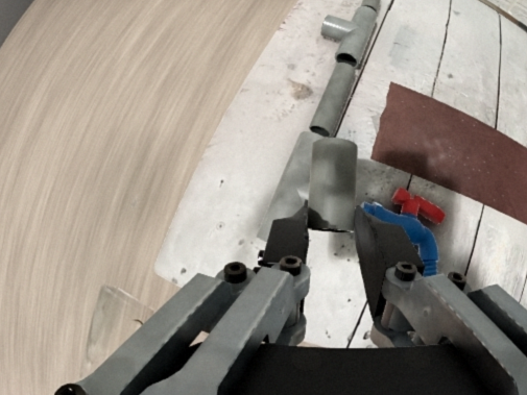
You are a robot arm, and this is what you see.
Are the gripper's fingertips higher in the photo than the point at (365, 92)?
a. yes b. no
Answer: b
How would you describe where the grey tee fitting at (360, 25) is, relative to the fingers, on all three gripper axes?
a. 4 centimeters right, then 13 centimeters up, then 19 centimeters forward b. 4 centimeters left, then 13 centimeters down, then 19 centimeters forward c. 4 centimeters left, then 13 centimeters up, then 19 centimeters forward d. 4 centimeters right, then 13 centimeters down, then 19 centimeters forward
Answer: a
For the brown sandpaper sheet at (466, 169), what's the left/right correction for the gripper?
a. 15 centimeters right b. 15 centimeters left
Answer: a
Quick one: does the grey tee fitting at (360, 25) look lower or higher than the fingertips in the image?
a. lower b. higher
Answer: b
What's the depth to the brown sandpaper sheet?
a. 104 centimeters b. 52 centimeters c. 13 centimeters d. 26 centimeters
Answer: d
